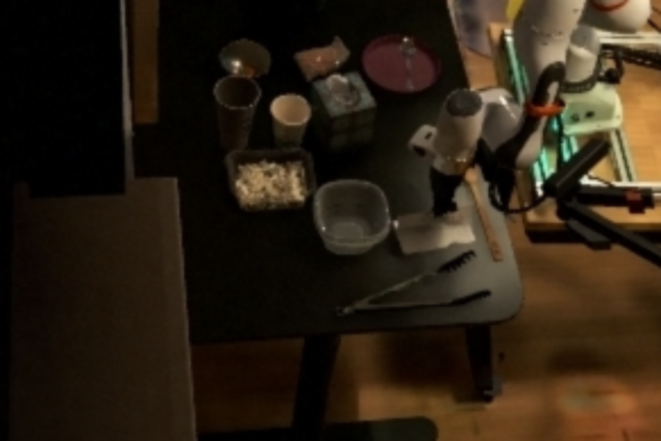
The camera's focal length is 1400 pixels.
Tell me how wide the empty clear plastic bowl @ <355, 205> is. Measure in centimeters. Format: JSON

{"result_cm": 17}

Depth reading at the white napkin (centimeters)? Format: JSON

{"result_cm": 304}

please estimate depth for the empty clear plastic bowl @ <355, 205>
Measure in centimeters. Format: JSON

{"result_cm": 302}

